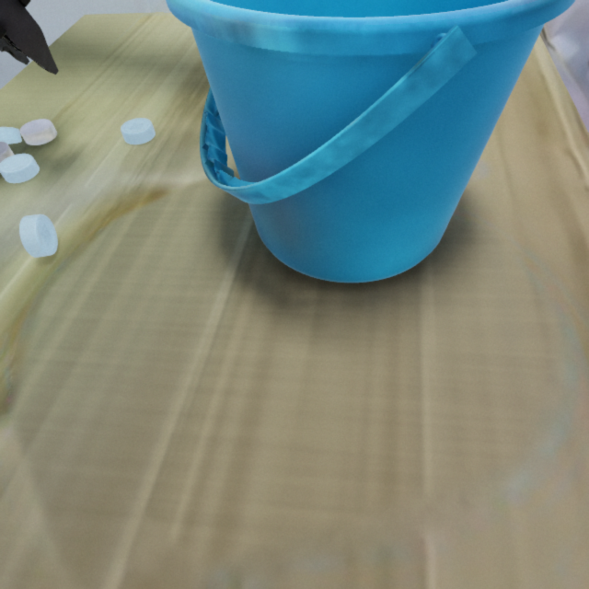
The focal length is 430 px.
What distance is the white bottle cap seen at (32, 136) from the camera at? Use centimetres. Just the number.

44.4

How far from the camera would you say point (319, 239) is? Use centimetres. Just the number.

26.9

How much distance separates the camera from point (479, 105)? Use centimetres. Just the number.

20.5

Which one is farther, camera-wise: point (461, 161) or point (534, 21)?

point (461, 161)

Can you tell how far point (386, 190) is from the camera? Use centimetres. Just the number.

23.0

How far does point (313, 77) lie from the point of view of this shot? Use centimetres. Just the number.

18.0

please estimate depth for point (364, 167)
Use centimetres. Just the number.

21.6

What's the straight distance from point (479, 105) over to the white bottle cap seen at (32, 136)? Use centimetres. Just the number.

43.8

